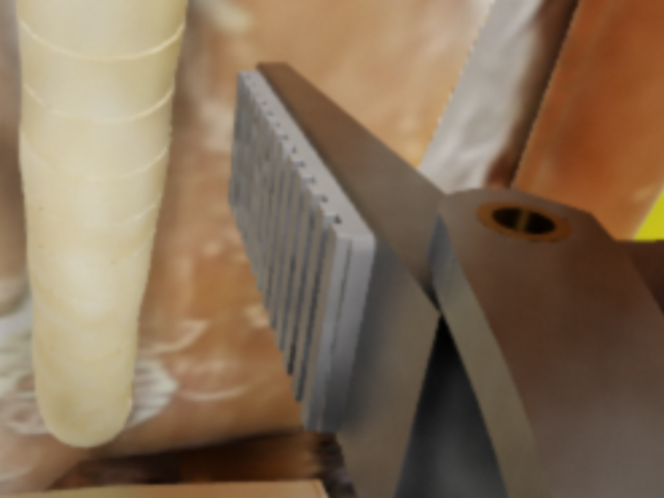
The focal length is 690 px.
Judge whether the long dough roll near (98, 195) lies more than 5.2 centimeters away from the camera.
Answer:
yes
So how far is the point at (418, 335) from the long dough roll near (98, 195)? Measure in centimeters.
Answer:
The long dough roll near (98, 195) lies at a distance from the point at (418, 335) of about 6.8 centimeters.
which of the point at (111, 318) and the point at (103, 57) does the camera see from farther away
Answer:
Between the point at (111, 318) and the point at (103, 57), the object deeper in the scene is the point at (111, 318).
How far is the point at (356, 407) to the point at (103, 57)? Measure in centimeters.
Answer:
The point at (356, 407) and the point at (103, 57) are 5.5 centimeters apart.
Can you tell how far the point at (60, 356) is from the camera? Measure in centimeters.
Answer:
Along the camera's viewing axis, the point at (60, 356) is 14.1 centimeters out.
